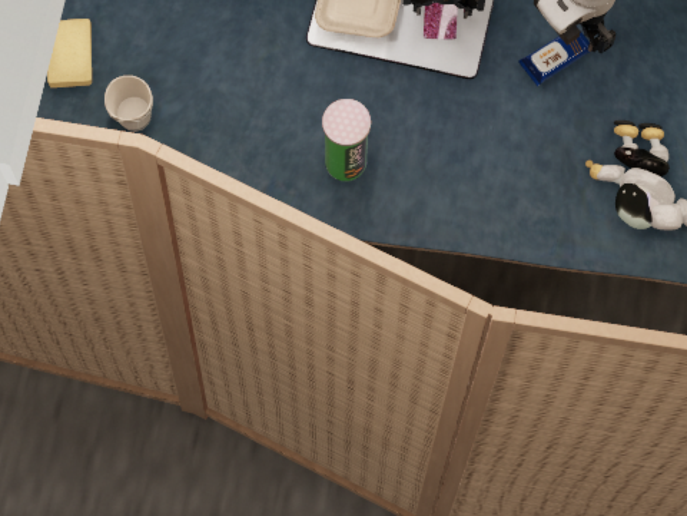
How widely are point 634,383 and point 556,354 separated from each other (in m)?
0.142

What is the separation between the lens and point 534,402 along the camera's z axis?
122.02 inches

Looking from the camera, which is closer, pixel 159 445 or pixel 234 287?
pixel 234 287

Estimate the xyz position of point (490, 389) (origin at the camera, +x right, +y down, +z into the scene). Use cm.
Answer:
(20.0, 17.8, 301.5)

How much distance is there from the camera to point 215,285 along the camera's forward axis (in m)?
3.276

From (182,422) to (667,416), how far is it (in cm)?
153.3

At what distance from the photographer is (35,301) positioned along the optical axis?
3.729m

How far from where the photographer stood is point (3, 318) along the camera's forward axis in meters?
3.964

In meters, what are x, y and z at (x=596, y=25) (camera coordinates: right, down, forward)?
(0.416, -0.383, 3.648)

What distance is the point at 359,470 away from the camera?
4102 mm

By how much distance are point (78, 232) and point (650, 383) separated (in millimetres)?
876

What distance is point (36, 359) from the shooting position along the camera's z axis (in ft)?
14.110

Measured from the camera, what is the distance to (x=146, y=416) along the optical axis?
14.367 feet

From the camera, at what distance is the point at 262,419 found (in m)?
4.117

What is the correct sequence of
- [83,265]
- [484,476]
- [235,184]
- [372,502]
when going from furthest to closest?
1. [372,502]
2. [484,476]
3. [83,265]
4. [235,184]

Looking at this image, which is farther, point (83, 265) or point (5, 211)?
point (83, 265)

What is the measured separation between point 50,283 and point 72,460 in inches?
34.57

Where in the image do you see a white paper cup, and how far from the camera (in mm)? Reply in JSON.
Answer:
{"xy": [123, 105], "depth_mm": 3770}
